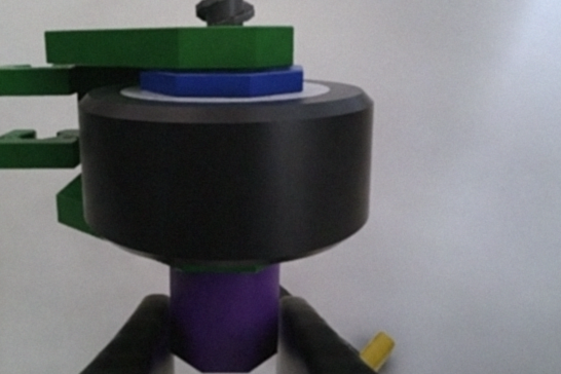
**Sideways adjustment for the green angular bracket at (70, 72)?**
0.038 m left to line up with the green angular bracket at (70, 72).

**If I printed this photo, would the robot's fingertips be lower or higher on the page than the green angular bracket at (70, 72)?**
The robot's fingertips are lower in the photo.

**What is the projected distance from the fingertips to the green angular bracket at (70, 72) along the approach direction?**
0.026 m along the approach axis.

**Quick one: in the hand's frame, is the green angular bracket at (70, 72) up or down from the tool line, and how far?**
Around 0.055 m up, I think.

